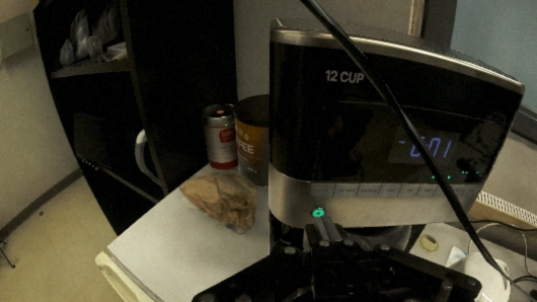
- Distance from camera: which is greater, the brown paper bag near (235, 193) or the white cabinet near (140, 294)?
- the brown paper bag
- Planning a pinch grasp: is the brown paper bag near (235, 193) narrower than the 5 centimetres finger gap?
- no
